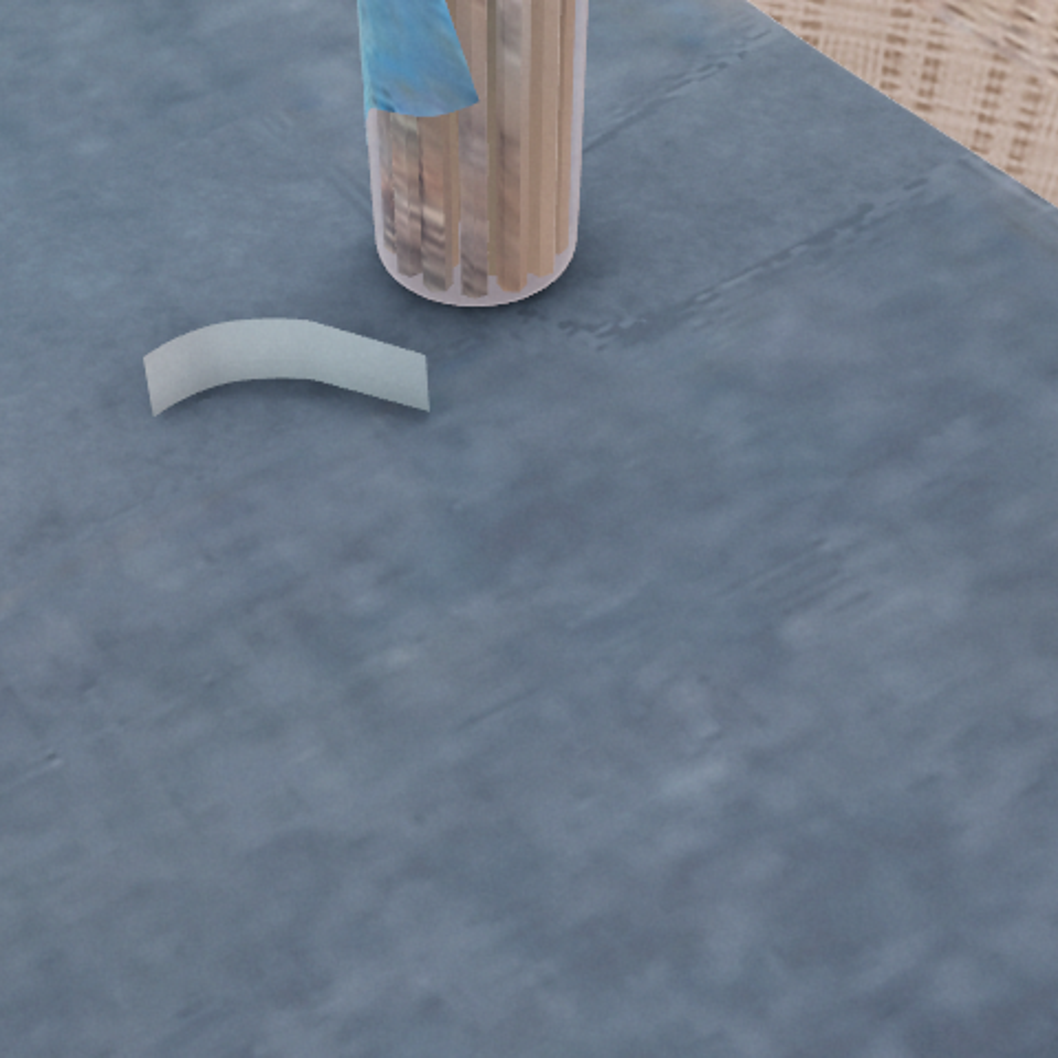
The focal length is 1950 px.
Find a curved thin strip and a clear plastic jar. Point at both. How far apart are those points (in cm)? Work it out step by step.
Curved thin strip: at (201, 349), depth ≈ 46.9 cm
Clear plastic jar: at (474, 93), depth ≈ 44.8 cm
Difference across the image ≈ 8.6 cm
Depth difference = 46.9 − 44.8 = 2.1 cm
Total distance = √(difference across the image² + depth difference²) = √(8.6² + 2.1²) = 8.9 cm
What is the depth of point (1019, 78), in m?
1.23
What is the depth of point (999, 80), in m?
1.24
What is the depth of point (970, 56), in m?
1.23
